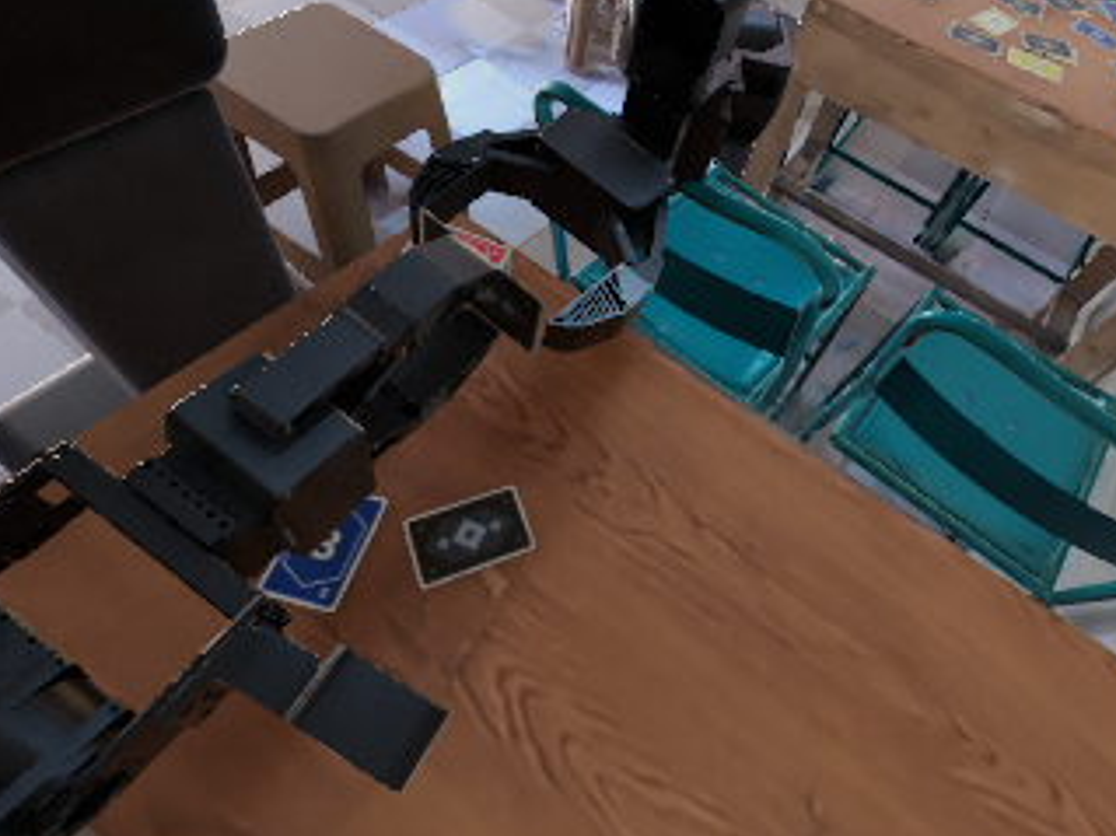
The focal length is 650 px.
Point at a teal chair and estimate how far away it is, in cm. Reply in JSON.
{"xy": [995, 459], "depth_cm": 65.2}
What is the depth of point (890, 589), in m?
0.515
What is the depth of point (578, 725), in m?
0.425
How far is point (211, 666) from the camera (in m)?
0.216
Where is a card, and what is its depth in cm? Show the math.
Position in the image: (502, 536)
Endpoints: (457, 503), (479, 569)
Size in the image = √((479 − 457)² + (569 − 503)²) = 70 px
Physical size ≈ 5.2 cm
Depth = focal length × physical size ÷ size in the image = 650 × 5.2 ÷ 70 = 48.3 cm
